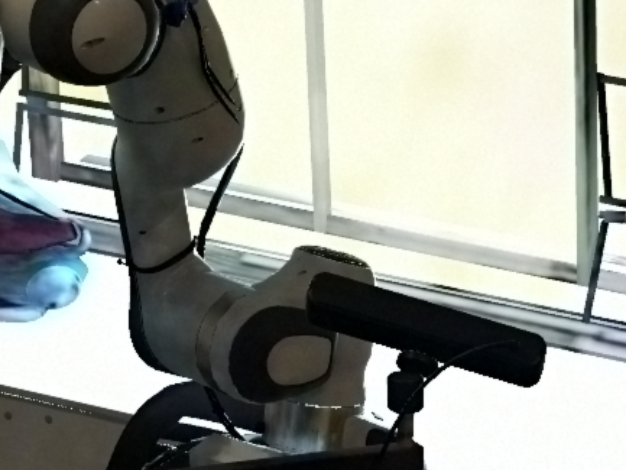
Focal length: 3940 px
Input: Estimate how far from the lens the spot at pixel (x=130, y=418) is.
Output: 13.1 ft
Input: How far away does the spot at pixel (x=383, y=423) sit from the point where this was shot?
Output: 11.5 ft
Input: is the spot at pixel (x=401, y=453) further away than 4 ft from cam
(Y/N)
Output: Y
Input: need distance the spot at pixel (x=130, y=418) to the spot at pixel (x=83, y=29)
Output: 3.1 ft
